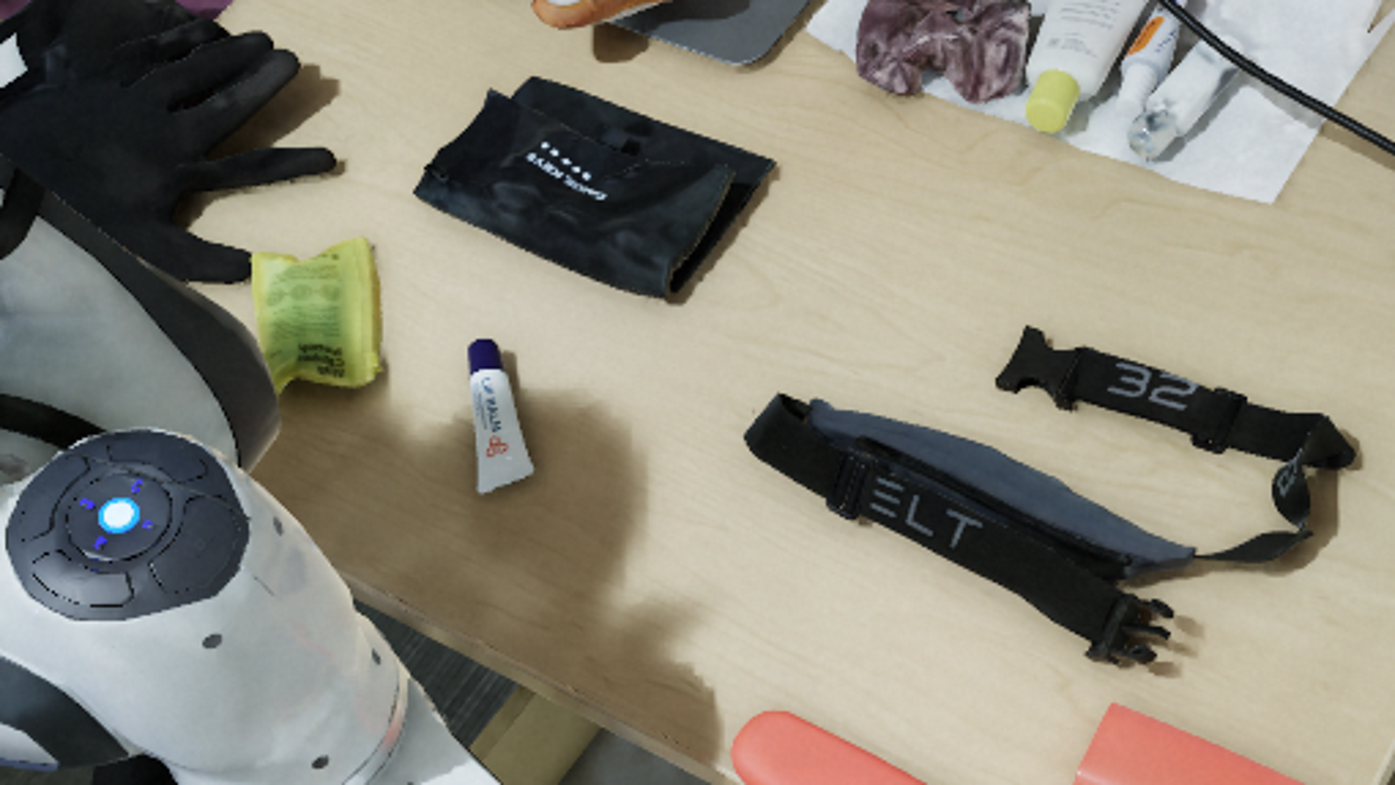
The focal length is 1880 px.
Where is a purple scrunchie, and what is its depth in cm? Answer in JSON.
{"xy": [988, 50], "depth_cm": 98.8}
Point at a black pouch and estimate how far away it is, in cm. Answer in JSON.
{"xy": [660, 184], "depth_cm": 96.7}
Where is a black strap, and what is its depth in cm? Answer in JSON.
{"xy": [876, 466], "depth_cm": 86.9}
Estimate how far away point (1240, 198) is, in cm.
93.8
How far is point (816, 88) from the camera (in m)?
1.018
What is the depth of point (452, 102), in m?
1.051
